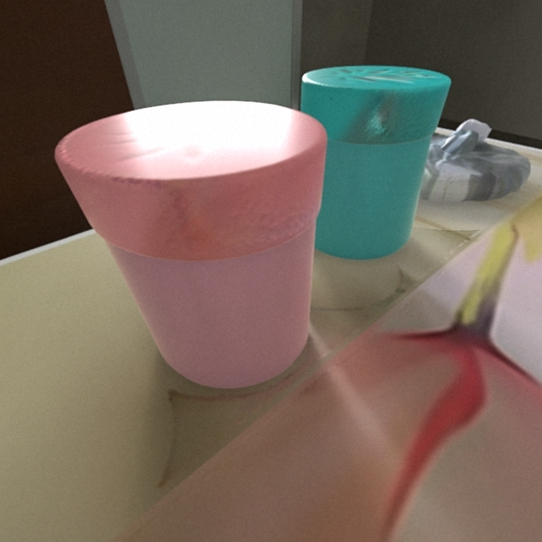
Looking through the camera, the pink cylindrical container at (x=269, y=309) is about 8.3 centimetres away.
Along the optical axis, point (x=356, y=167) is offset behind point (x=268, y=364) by 3.4 centimetres.
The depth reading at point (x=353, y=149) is 13.0 centimetres.
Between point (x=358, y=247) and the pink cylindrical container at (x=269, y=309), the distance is 8.8 centimetres.
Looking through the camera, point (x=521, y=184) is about 21.4 centimetres away.
